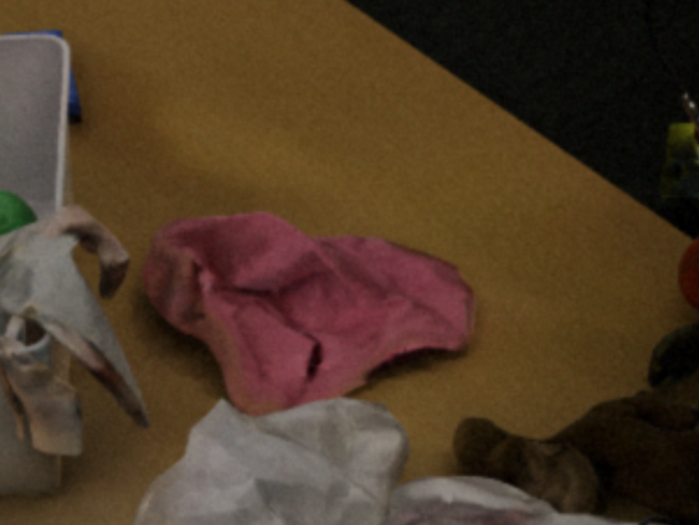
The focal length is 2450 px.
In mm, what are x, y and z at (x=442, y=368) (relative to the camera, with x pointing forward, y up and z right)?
(1880, -81, 71)

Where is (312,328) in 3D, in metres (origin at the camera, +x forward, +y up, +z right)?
(1.904, -0.051, -0.029)

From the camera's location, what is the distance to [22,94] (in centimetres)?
198.3

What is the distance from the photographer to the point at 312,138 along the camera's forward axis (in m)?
2.109

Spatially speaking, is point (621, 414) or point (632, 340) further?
point (632, 340)

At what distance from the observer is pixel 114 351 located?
1.732 m

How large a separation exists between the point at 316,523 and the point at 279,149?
21.24 inches

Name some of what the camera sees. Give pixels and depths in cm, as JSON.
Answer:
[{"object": "pink cloth", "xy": [235, 275], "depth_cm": 191.6}]

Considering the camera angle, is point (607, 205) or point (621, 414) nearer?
point (621, 414)

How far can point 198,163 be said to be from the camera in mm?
2085

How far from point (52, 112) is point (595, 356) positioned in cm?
48.5

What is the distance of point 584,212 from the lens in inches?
79.60

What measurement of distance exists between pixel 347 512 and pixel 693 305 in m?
0.382

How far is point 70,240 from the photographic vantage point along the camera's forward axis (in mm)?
1738

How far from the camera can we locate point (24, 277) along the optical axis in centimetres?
170.0

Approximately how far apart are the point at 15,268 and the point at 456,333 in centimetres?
36.8

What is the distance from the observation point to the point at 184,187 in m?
2.061

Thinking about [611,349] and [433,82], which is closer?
[611,349]
